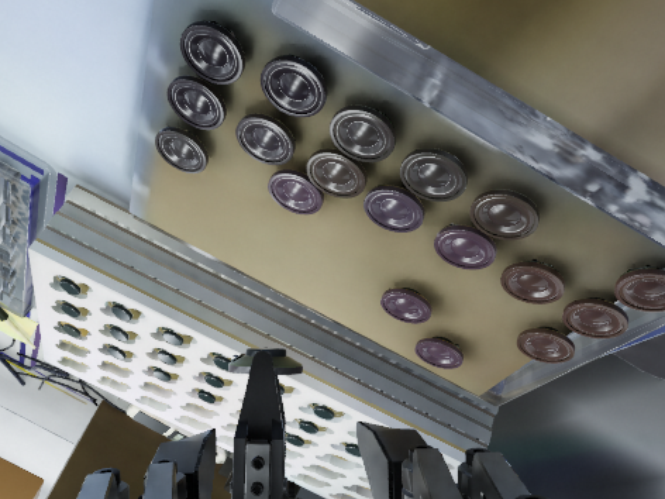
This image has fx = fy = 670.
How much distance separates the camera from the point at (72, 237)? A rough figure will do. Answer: About 0.52 meters from the camera.
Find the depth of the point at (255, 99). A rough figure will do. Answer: The camera is 0.34 meters from the point at (255, 99).
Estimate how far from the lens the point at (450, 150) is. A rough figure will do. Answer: 0.33 meters or so.
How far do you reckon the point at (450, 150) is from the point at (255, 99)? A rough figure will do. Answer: They're about 0.10 meters apart.
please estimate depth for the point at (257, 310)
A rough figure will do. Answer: The camera is 0.54 meters from the point at (257, 310).
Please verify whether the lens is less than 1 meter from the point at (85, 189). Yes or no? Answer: Yes
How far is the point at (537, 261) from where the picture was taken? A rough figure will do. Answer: About 0.36 meters.
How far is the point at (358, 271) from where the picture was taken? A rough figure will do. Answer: Approximately 0.43 meters.
